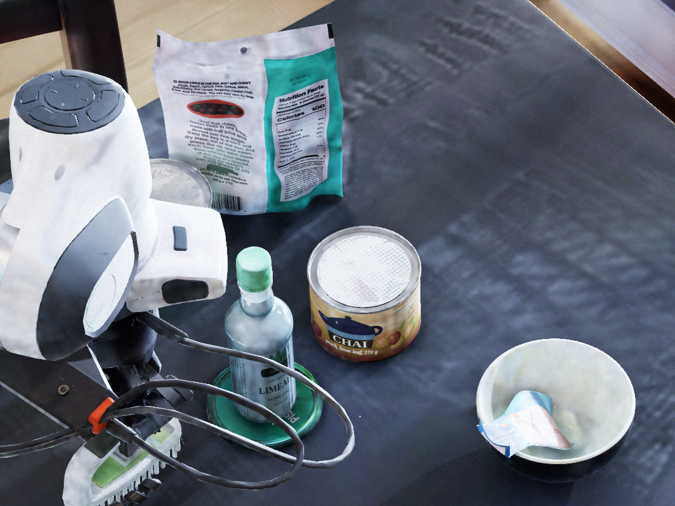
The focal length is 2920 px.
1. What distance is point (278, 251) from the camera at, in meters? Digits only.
2.31
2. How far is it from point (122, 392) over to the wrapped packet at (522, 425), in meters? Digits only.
0.30
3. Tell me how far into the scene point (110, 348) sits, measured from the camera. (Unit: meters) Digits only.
1.96
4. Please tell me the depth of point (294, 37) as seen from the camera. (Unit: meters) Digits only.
2.19
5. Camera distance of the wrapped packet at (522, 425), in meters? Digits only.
2.12
